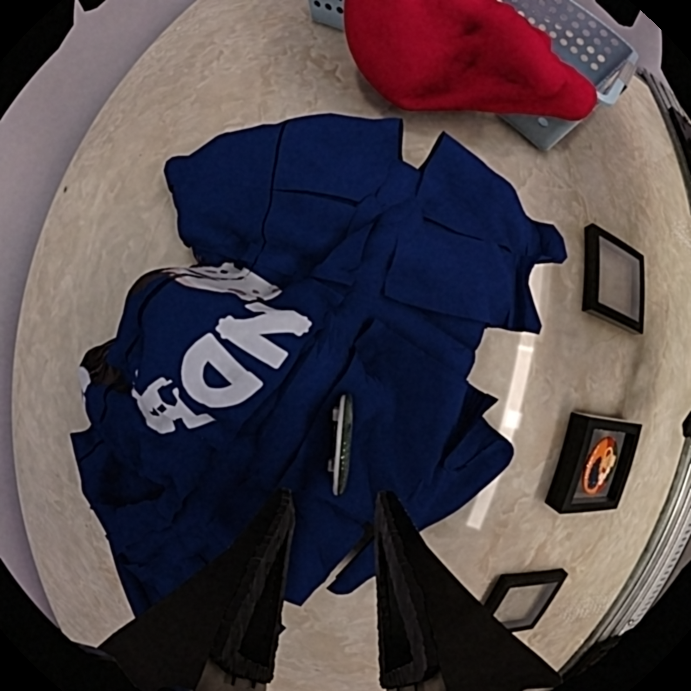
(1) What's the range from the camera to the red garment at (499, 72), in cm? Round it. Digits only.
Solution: 10
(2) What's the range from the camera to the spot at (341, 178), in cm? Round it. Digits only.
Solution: 13
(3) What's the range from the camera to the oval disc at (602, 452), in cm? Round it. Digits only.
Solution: 15
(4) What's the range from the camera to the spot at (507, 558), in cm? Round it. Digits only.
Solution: 17
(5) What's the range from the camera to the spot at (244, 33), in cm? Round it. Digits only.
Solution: 19
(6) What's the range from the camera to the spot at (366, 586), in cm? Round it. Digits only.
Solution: 17
